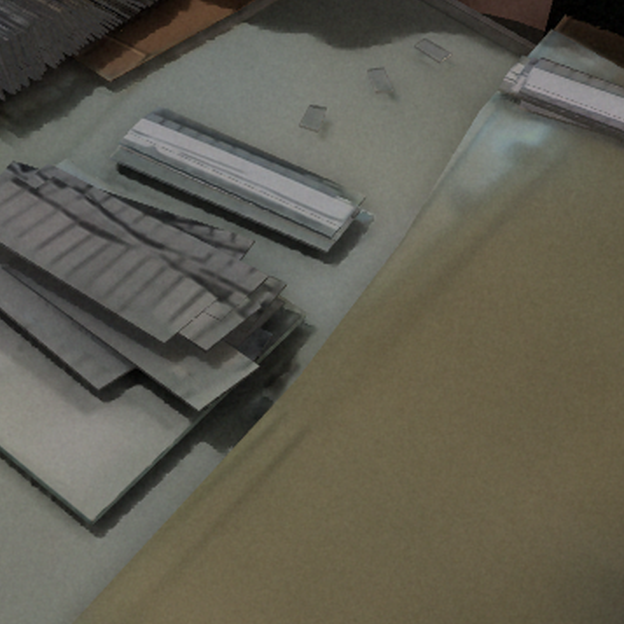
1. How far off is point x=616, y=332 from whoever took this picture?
842mm.
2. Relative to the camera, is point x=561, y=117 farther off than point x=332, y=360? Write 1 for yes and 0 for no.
1
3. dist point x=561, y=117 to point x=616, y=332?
167mm.
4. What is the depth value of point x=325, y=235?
877mm.
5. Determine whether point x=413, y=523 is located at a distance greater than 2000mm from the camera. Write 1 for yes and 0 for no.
0
